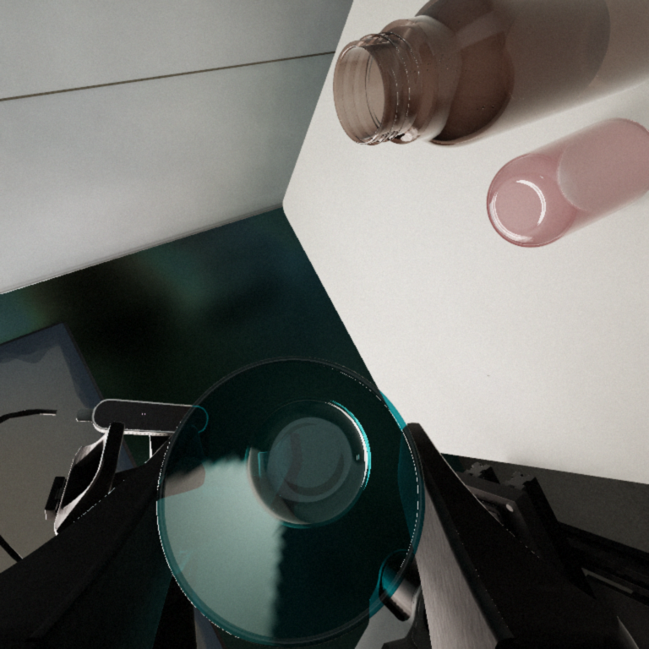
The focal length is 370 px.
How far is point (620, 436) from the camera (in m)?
0.364
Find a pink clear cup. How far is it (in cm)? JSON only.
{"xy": [564, 188], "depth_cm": 22.1}
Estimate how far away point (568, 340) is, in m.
0.369
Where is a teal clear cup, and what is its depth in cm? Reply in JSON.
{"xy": [272, 544], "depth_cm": 14.3}
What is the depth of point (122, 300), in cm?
164.2
